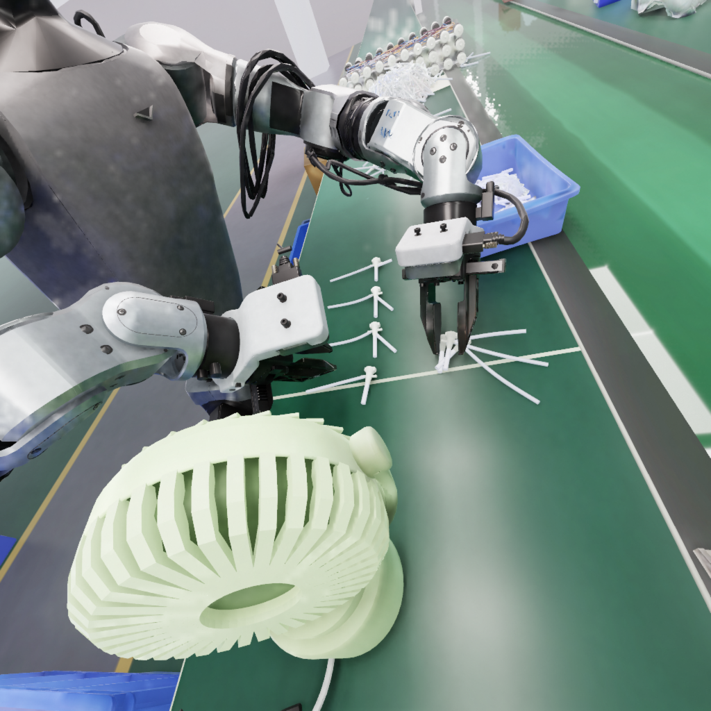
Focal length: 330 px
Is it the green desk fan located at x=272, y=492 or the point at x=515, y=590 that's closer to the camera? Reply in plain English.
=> The green desk fan located at x=272, y=492 and the point at x=515, y=590 differ in depth, and the closer of them is the green desk fan located at x=272, y=492.
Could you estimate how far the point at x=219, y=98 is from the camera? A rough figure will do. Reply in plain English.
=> The camera depth at the point at x=219, y=98 is 36 cm.
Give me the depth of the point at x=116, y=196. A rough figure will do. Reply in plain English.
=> From the look of it, the point at x=116, y=196 is 25 cm from the camera.
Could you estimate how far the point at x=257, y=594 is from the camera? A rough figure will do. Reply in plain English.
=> The distance between the camera and the point at x=257, y=594 comes out to 15 cm.
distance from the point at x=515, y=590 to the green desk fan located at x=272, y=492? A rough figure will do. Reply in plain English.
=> A string stretched from the point at x=515, y=590 to the green desk fan located at x=272, y=492 would measure 20 cm.
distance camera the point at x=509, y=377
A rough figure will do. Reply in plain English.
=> The camera sees the point at x=509, y=377 at a depth of 32 cm.
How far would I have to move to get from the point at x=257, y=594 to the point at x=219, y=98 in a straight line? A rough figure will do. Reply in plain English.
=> The distance separating the point at x=257, y=594 and the point at x=219, y=98 is roughly 46 cm.
